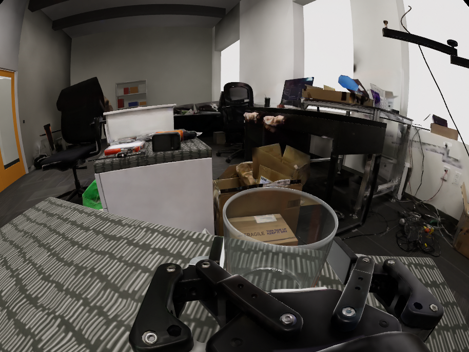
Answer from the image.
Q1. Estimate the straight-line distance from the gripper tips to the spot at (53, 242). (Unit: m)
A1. around 0.304m

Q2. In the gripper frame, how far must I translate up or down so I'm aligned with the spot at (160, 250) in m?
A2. down 0.042m

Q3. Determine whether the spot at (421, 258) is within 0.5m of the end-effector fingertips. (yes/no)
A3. yes

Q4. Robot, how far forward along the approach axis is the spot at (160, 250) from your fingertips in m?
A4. around 0.054m

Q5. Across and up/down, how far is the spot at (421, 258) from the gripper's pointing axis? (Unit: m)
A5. right 0.225m / down 0.055m

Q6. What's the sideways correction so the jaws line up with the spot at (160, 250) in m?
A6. left 0.124m

